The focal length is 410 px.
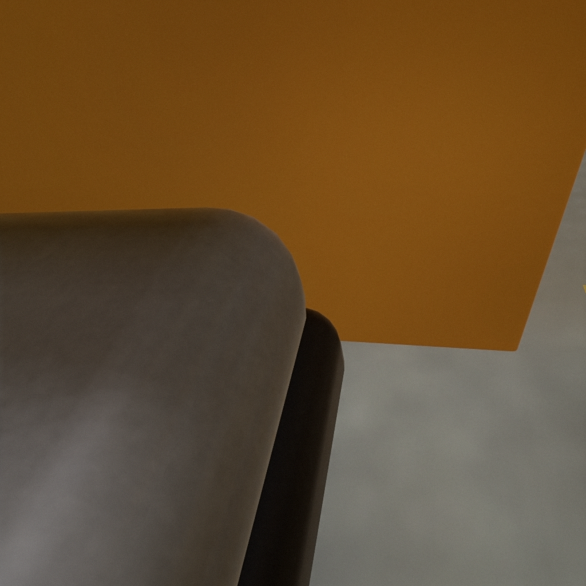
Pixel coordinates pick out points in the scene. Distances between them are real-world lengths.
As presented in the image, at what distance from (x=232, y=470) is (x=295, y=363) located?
0.093m

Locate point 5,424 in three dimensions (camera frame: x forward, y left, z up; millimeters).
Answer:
(111, 78, -36)

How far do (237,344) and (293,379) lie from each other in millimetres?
76

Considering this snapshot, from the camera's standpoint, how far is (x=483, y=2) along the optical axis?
6.26 inches

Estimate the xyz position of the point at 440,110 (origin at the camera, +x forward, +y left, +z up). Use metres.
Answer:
(0.192, -0.069, 0.085)

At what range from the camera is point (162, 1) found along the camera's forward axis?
0.184m

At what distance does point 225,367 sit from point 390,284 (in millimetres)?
180

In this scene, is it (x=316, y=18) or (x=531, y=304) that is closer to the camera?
(x=316, y=18)

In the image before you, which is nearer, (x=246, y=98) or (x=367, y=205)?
(x=246, y=98)

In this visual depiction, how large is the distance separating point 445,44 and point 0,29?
21.9cm

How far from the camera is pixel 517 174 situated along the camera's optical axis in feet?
0.677

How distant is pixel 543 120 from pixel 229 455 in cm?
19.3

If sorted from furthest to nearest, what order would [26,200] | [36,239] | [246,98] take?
[26,200]
[246,98]
[36,239]

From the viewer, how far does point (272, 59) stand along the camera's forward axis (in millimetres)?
191

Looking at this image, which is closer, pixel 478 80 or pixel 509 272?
pixel 478 80

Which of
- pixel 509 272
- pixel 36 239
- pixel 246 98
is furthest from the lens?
pixel 509 272

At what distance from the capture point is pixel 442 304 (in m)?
0.287

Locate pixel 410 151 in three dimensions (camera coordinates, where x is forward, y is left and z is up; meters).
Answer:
(0.210, -0.060, 0.072)

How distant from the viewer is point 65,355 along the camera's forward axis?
125 millimetres

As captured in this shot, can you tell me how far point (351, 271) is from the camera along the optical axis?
0.928 feet

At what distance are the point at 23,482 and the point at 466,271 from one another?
0.245 metres

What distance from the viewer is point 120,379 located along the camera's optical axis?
4.56 inches

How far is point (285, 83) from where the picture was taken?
7.81 inches
